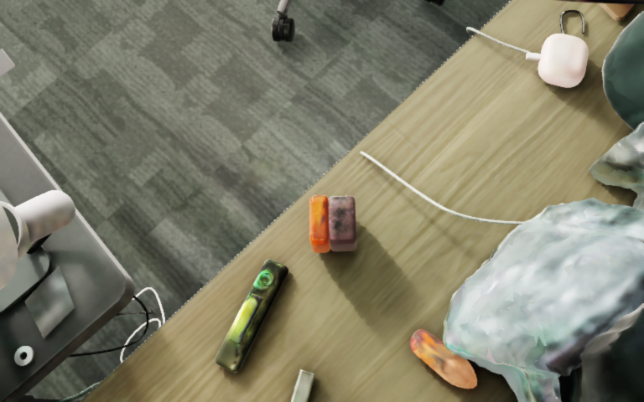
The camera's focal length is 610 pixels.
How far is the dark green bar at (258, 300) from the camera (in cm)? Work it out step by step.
Actual size ≈ 11.1 cm
Opposite edges: (225, 368), (278, 262)
Size in the image = √((278 − 225)² + (368 − 262)²) = 119 px
Depth = focal length × actual size ÷ size in the image = 610 × 11.1 ÷ 119 = 56.9 cm
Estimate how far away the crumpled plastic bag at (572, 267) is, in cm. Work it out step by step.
Actual size ≈ 18.4 cm
Opposite edges: (488, 370), (625, 205)
Size in the image = √((625 − 488)² + (370 − 205)²) = 214 px
Depth = focal length × actual size ÷ size in the image = 610 × 18.4 ÷ 214 = 52.4 cm
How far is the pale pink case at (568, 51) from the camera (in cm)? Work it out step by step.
Actual size ≈ 5.0 cm
Opposite edges: (550, 36), (586, 66)
Size in the image = √((586 − 550)² + (66 − 36)²) = 47 px
Depth = focal length × actual size ÷ size in the image = 610 × 5.0 ÷ 47 = 64.9 cm
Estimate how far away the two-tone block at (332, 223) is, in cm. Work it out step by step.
Actual size ≈ 5.2 cm
Opposite edges: (332, 197), (332, 250)
Size in the image = 250 − 197 = 53 px
Depth = focal length × actual size ÷ size in the image = 610 × 5.2 ÷ 53 = 59.8 cm
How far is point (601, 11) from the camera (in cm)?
67.7
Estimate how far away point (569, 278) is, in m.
0.493
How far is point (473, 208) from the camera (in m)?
0.615
